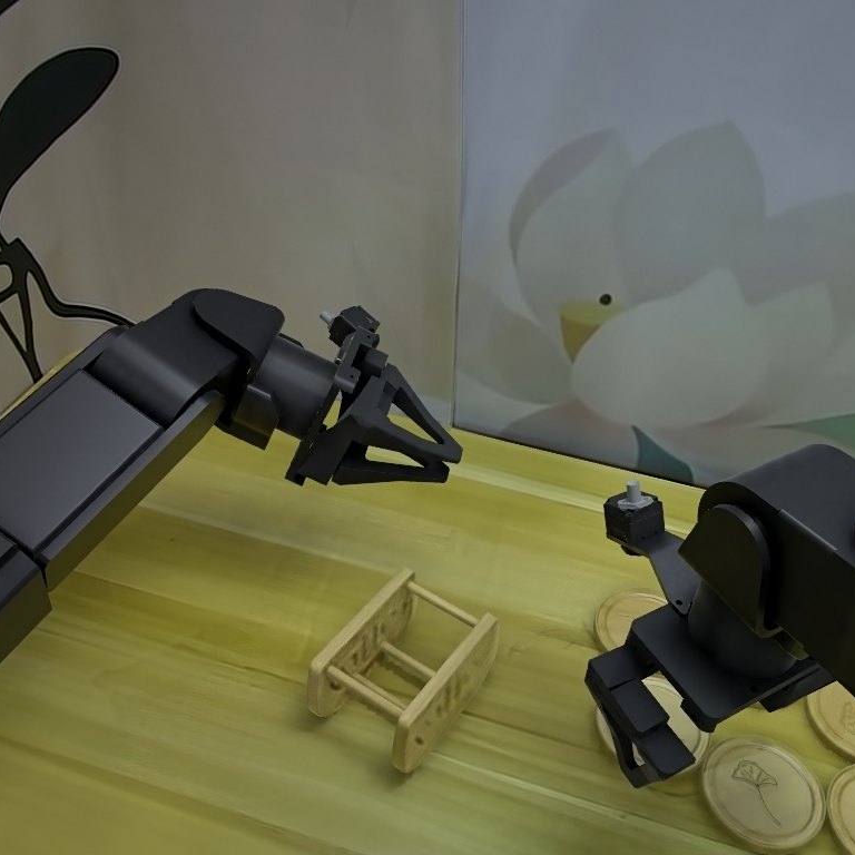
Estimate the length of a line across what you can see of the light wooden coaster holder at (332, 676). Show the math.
Real size ≈ 10.1 cm
Edge pixels: (345, 625), (466, 705)
Size in pixels = √((466 - 345)² + (705 - 625)²) = 145 px
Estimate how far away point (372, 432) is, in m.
0.60
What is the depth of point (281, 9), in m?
0.68
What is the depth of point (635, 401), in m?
0.81
